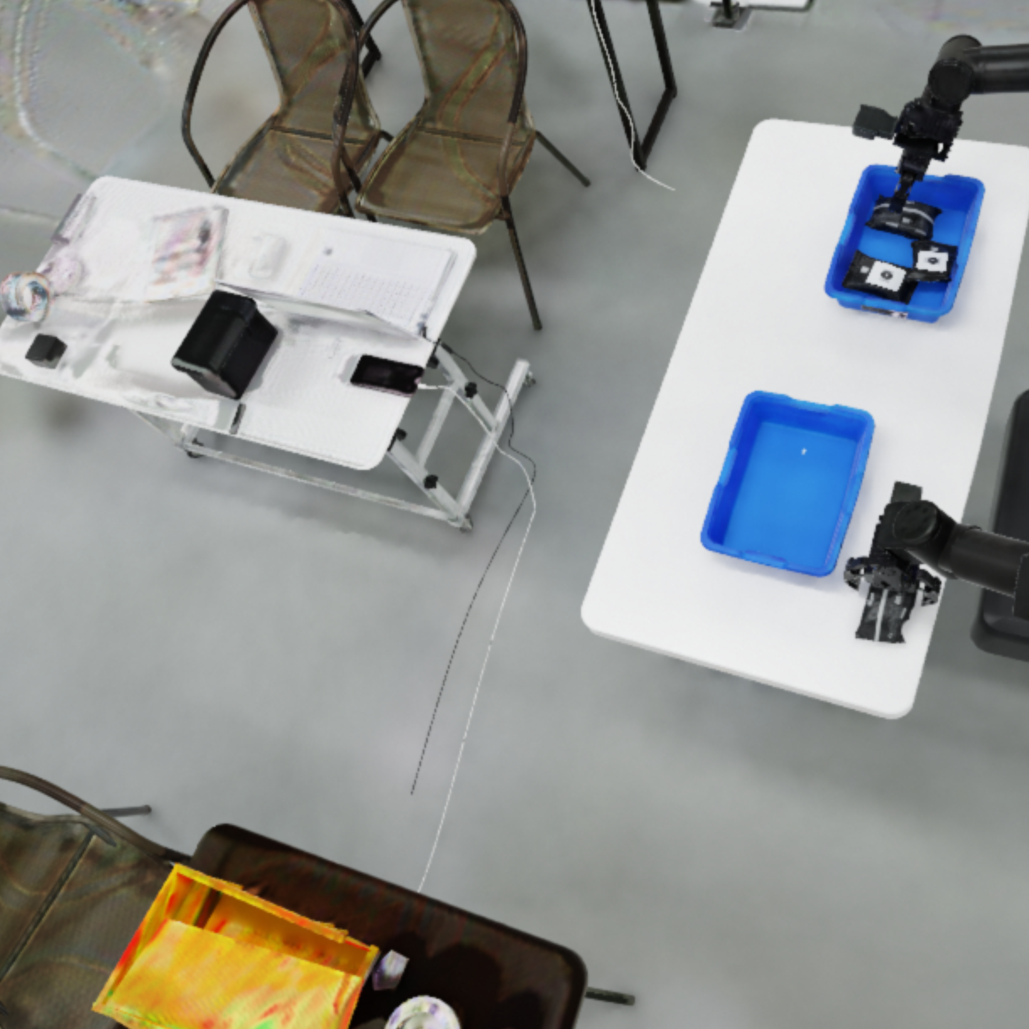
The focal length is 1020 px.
Q1. 0.2 meters of clearance, enough for the blue bin at (767, 470)? (Y/N)
A1. N

Q2. What's nearer the camera in this picture, the table at (282, 391) or the blue bin at (767, 470)?
A2. The blue bin

